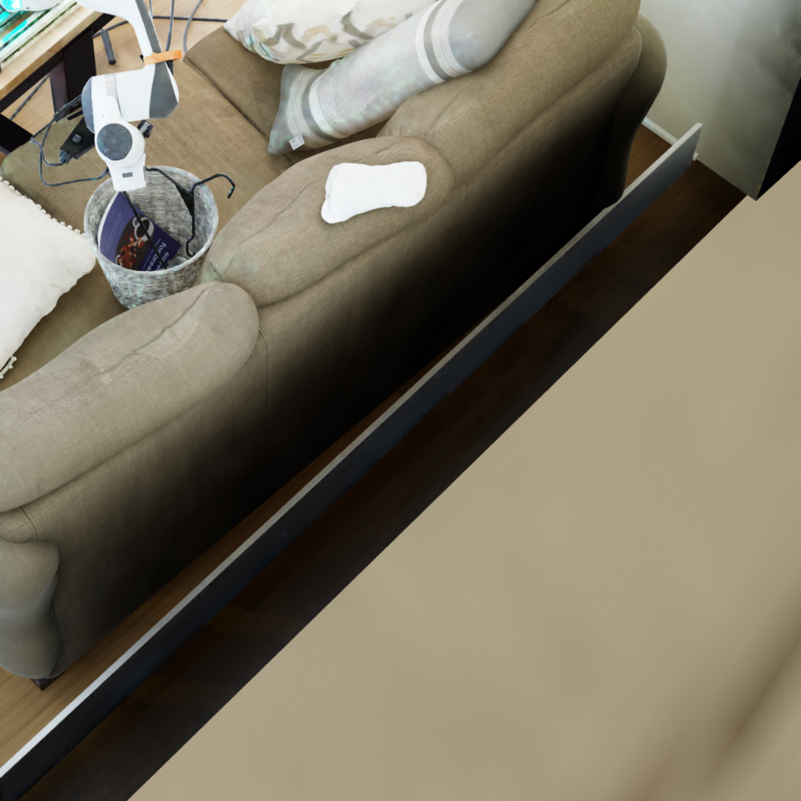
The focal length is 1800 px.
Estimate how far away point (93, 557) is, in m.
3.67
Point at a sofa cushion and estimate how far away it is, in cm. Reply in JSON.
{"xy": [101, 385], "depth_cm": 340.3}
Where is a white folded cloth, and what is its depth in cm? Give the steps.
Position in the image: (354, 193)
Opposite edges: (325, 196), (426, 173)
Span in pixels = √((426 − 325)² + (196 − 173)²) = 104 px
True span ≈ 21.6 cm
Distance from the camera = focal length × true span ÷ span in pixels = 1800 × 21.6 ÷ 104 = 373.8 cm
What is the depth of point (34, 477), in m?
3.31
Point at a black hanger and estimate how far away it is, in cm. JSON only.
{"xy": [189, 194], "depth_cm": 387.1}
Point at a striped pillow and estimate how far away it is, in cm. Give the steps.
Position in the image: (465, 30)
Opposite edges: (275, 117), (531, 10)
Span in pixels = √((531 − 275)² + (117 − 10)²) = 277 px
True span ≈ 64.5 cm
Distance from the camera = focal length × true span ÷ span in pixels = 1800 × 64.5 ÷ 277 = 419.1 cm
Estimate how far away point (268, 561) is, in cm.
417.8
